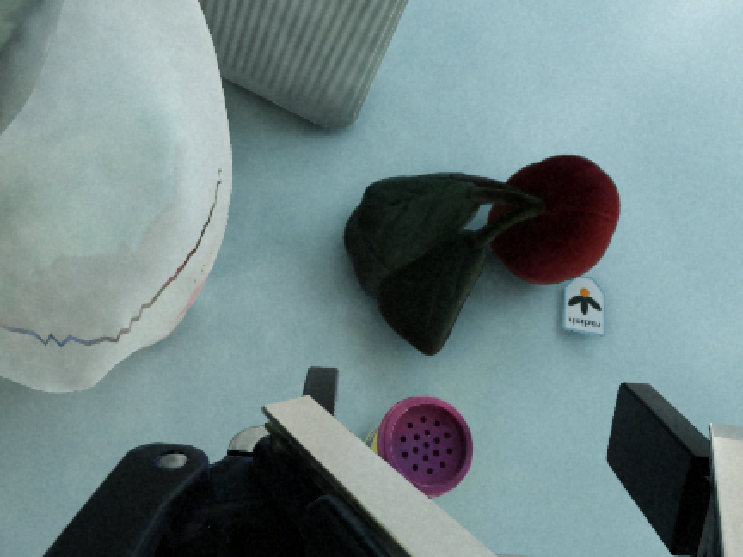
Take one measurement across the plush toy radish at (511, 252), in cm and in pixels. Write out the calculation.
Real size ≈ 15.9 cm
Edge pixels: (354, 270), (610, 242)
Size in the image = √((610 − 354)² + (270 − 242)²) = 258 px
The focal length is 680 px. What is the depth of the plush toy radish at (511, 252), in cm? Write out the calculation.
Depth = focal length × real size ÷ size in the image = 680 × 15.9 ÷ 258 = 41.9 cm
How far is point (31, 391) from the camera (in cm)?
33.9
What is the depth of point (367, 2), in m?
0.36
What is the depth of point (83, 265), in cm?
20.0
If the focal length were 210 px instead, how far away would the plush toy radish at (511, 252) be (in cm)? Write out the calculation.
Depth = focal length × real size ÷ size in the image = 210 × 15.9 ÷ 258 = 12.9 cm
